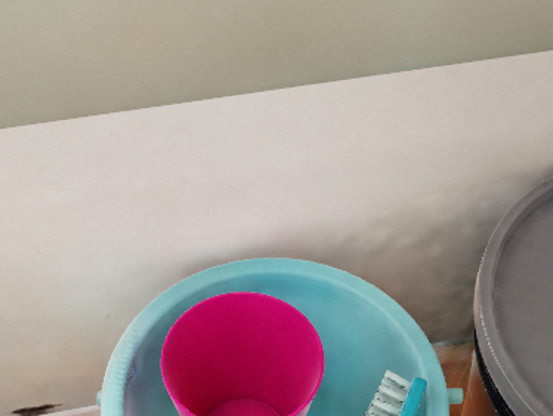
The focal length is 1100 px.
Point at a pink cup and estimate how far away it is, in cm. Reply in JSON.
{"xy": [246, 413], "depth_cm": 69.0}
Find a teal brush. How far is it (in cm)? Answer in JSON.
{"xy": [394, 413], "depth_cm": 59.5}
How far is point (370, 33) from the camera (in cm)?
54.8
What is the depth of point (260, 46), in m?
0.538
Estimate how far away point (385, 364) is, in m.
0.675
